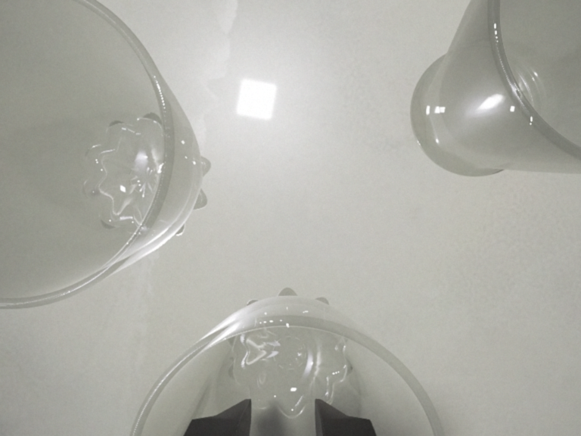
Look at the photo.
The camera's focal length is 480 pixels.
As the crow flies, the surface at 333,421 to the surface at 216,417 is 0.03 metres.
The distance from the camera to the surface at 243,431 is 0.13 metres.
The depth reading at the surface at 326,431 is 0.11 metres.
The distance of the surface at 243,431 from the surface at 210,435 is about 0.02 metres.
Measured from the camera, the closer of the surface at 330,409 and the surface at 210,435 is the surface at 210,435.
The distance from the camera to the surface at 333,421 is 0.12 metres.
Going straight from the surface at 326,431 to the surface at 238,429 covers 0.02 metres.
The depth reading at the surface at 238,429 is 0.11 metres.
